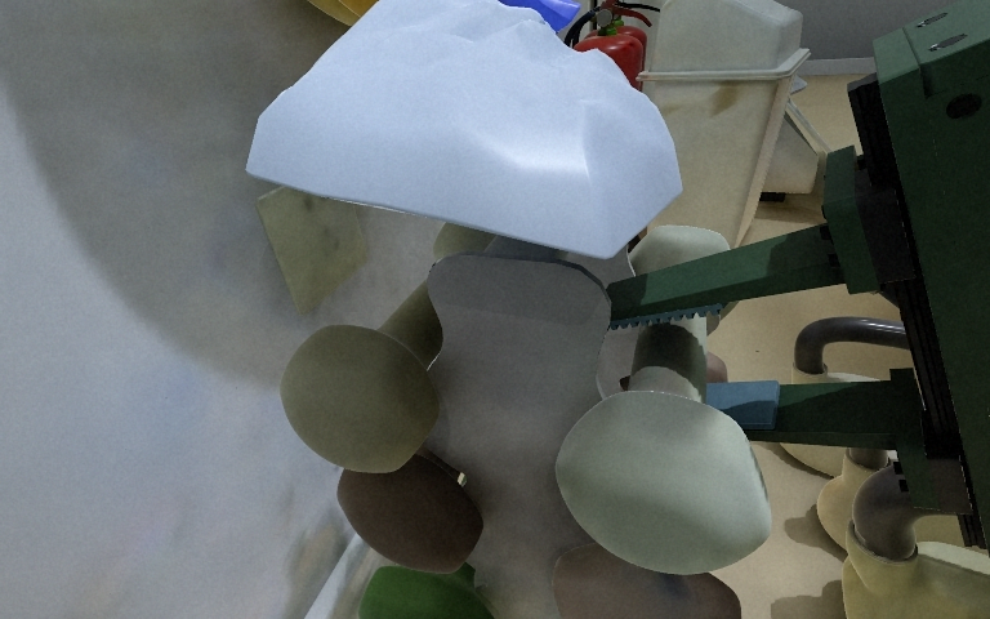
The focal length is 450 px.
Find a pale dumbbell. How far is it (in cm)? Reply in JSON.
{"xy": [654, 498], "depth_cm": 11.3}
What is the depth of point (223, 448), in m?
0.273
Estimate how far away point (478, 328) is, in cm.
15.2
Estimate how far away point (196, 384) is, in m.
0.251
